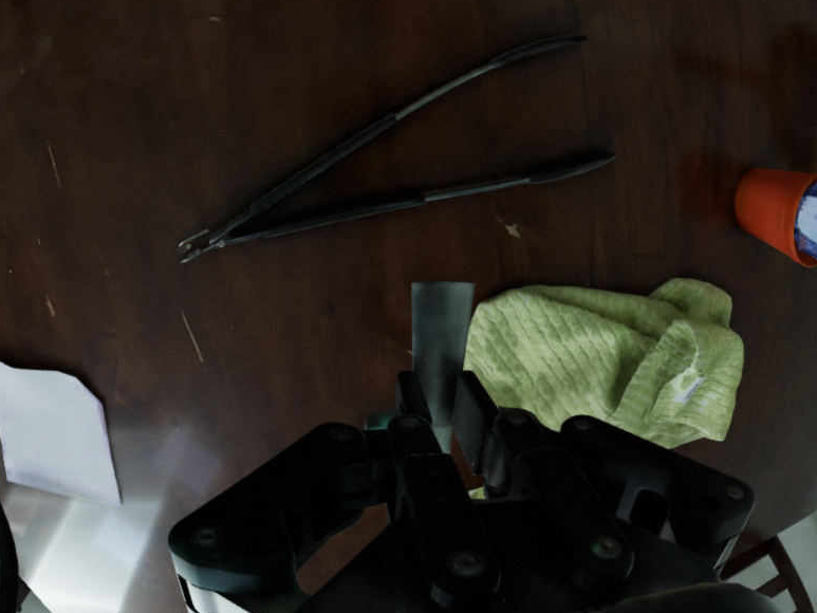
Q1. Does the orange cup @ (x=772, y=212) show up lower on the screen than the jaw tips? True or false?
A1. false

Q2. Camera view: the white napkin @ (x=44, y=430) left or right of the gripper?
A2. left

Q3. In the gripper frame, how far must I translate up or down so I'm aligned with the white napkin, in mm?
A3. 148 mm down

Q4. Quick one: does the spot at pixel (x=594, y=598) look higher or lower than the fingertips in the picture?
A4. lower

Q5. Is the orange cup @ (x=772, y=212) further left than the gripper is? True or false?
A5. false

